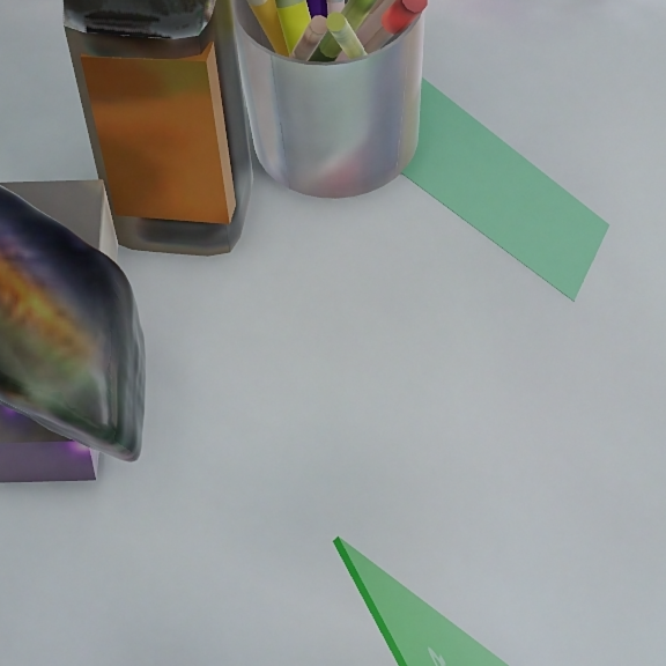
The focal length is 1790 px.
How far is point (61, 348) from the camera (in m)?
0.70
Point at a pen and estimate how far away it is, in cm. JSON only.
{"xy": [340, 30], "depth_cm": 70.3}
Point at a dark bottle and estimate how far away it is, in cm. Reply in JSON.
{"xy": [156, 87], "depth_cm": 74.0}
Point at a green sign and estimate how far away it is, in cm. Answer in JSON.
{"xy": [420, 641], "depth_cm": 56.4}
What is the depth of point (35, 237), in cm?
73.2
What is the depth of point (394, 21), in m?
0.78
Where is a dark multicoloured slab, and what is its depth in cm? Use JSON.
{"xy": [16, 318], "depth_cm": 70.0}
